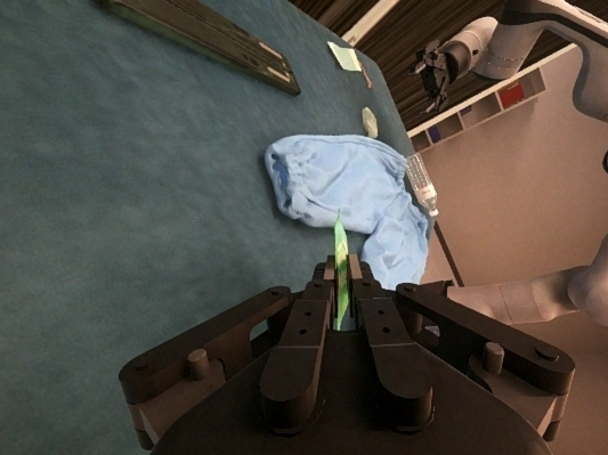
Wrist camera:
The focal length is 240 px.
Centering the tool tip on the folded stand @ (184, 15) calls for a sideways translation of 0.166 metres left.
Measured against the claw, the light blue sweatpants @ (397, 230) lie right.
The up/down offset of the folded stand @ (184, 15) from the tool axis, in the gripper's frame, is 0.218 metres up.
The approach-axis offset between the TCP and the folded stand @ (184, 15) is 0.164 metres.
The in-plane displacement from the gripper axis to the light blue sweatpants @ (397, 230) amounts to 0.124 metres right and 0.074 metres down.
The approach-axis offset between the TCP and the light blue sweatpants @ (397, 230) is 0.370 metres.
